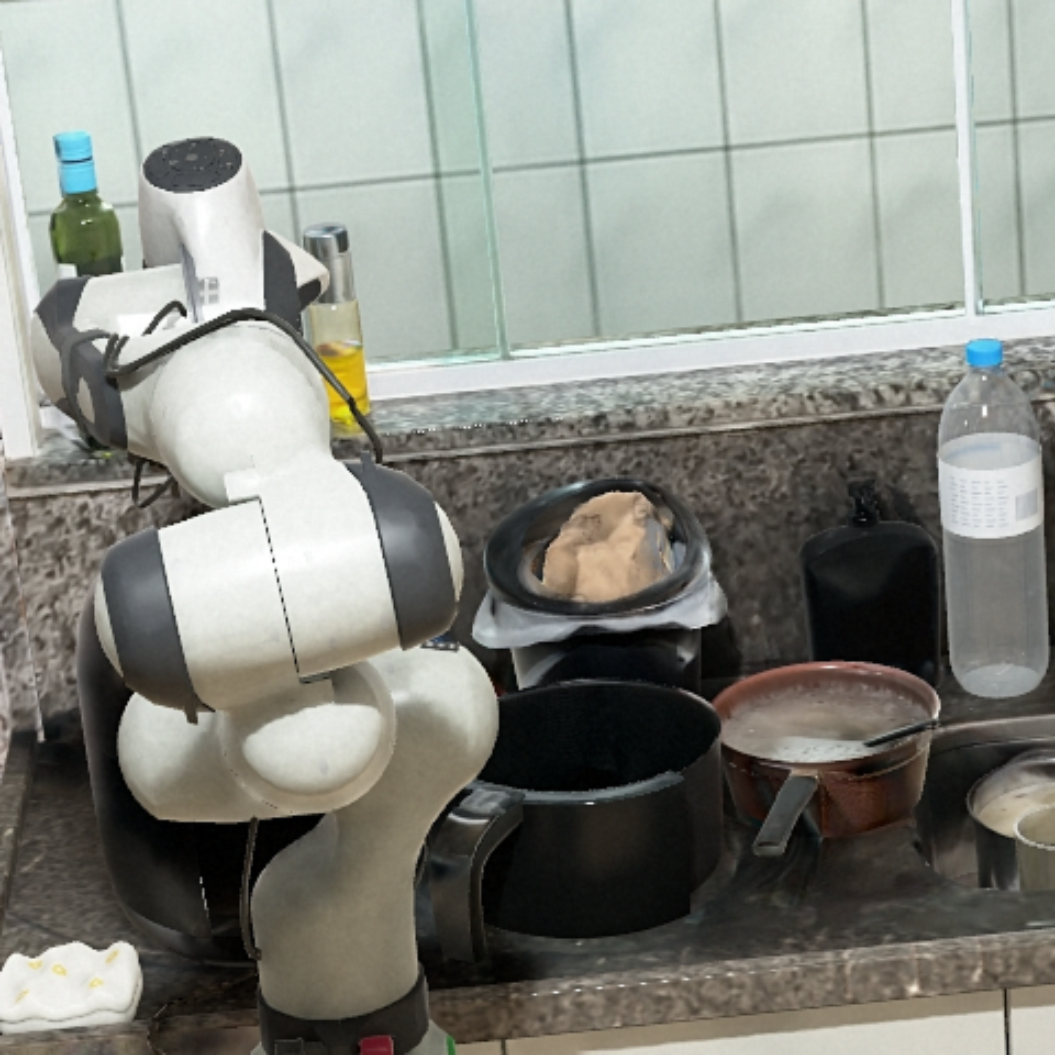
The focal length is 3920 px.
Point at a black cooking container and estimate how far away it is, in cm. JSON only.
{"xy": [587, 827], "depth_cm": 303.8}
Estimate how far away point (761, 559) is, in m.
3.49
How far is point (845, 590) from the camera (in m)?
3.41
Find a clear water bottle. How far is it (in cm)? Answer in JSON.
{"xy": [970, 436], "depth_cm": 335.1}
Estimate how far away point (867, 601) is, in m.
3.42
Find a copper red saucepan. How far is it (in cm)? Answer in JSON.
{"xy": [805, 772], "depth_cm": 317.7}
